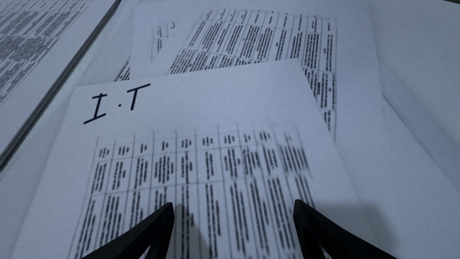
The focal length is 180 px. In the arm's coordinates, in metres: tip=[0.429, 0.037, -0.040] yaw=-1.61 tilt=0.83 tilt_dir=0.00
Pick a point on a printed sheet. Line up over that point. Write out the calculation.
Printed sheet: pixel (13, 143)
Going straight down, the gripper lands at: (232, 209)
Gap right in the image ≈ -0.190 m
Gap up in the image ≈ 0.054 m
Image right, in the arm's axes = (cos(yaw), sin(yaw)) = (cos(-1.61), sin(-1.61)) = (-0.039, -0.999)
Image up, in the arm's axes = (-sin(yaw), cos(yaw)) = (0.999, -0.039)
Move = gap right · image right + gap up · image up = -0.190 · (-0.039, -0.999) + 0.054 · (0.999, -0.039) = (0.061, 0.188) m
New position = tip + move = (0.429, 0.037) + (0.061, 0.188) = (0.490, 0.225) m
Length of the move = √(0.061² + 0.188²) = 0.198 m
Lined up already (within 0.02 m)? 0.198 ≥ 0.02, so no
